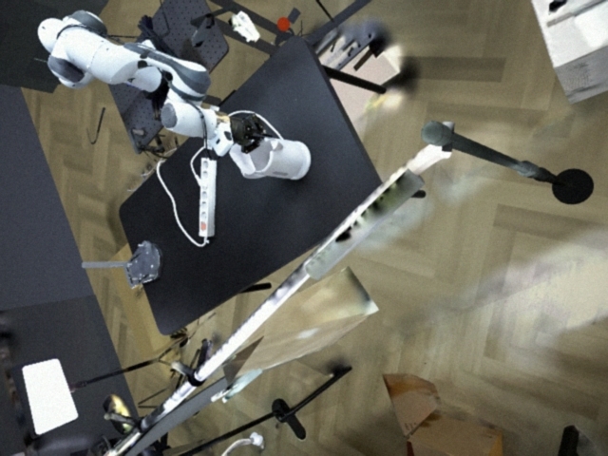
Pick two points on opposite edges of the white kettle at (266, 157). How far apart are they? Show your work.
True size ≈ 12.5 cm
Edge pixels: (266, 136), (266, 175)
Size in the image = 175 − 136 = 39 px
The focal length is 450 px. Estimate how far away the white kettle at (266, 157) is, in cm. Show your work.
Distance from the camera = focal length × true size ÷ size in the image = 450 × 12.5 ÷ 39 = 144.2 cm
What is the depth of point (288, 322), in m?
0.876
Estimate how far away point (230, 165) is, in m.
1.791
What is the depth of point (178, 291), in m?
2.004
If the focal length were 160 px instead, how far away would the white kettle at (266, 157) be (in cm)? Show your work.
Distance from the camera = focal length × true size ÷ size in the image = 160 × 12.5 ÷ 39 = 51.3 cm
